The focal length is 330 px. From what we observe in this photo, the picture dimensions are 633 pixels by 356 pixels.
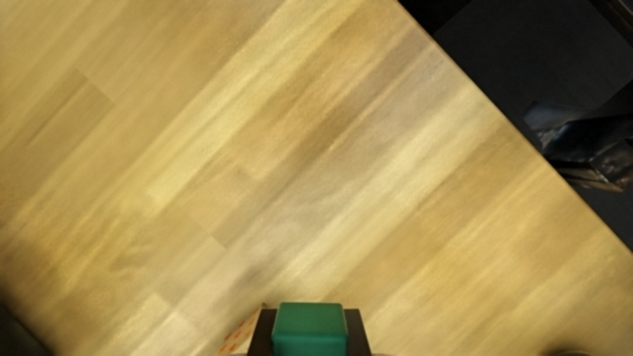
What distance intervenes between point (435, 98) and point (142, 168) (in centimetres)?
15.6

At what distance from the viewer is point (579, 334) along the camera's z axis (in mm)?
186

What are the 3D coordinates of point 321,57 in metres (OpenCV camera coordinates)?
(0.002, -0.061, 0.169)

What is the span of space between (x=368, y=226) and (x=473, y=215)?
0.057 meters

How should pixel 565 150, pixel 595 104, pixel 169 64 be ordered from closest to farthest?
1. pixel 169 64
2. pixel 565 150
3. pixel 595 104

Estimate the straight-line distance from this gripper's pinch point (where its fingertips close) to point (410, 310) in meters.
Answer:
0.075

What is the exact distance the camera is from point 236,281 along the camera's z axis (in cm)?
18.1

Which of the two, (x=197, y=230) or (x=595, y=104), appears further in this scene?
(x=595, y=104)

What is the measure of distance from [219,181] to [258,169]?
21 millimetres

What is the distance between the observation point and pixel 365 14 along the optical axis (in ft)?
0.547

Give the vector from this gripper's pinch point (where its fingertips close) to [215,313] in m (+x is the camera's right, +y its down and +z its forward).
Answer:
(-0.053, 0.013, 0.050)

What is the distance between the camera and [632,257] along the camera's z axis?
182mm

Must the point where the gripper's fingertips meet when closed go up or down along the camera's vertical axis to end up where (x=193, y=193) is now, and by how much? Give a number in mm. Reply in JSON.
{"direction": "up", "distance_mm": 53}

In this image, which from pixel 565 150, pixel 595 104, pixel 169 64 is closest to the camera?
pixel 169 64

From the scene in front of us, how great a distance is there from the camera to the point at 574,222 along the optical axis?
179mm

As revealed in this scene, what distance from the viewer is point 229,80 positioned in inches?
6.67

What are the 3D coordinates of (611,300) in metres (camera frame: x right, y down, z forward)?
(0.163, 0.068, 0.184)

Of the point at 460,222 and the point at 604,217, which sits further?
the point at 604,217

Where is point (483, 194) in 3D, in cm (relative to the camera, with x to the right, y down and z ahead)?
(8.9, 0.9, 17.7)

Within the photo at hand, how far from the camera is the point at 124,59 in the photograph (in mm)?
168

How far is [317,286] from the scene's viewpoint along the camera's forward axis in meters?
0.182

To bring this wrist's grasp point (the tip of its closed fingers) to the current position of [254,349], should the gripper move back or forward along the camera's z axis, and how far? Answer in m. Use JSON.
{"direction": "back", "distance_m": 0.028}

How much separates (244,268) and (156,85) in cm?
10.5

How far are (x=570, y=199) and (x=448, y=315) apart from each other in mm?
90

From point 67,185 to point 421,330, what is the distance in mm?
205

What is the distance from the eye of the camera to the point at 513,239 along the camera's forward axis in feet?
0.591
